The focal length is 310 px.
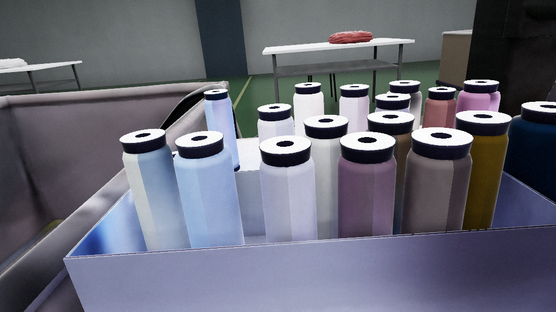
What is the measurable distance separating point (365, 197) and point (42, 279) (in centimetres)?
17.9

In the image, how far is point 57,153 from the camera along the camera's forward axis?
0.88 metres

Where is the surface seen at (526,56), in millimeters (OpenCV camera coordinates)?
(645, -258, 810)

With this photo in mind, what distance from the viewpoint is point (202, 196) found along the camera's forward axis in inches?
7.16

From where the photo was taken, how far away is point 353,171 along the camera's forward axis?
0.16m

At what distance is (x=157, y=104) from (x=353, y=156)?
0.78m

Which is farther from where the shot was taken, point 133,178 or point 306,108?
point 306,108

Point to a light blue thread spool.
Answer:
(215,205)

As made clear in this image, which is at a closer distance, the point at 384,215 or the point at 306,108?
the point at 384,215

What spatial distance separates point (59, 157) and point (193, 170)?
91.2cm

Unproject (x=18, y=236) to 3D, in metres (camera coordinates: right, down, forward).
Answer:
(-0.689, 0.214, 0.831)

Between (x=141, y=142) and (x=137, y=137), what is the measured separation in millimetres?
10

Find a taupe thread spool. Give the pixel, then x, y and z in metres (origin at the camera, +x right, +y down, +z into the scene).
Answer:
[425, 169], at (0.074, 0.007, 0.156)

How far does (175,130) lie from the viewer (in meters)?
0.41

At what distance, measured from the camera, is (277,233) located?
177mm

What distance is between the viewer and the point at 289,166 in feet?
0.53

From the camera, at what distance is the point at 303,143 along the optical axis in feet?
0.56

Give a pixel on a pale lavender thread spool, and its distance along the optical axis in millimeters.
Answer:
(294,203), 167 millimeters

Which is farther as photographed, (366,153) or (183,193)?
(183,193)

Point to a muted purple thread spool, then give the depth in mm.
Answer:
[364,211], 164 mm

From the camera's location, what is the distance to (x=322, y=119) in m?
0.20
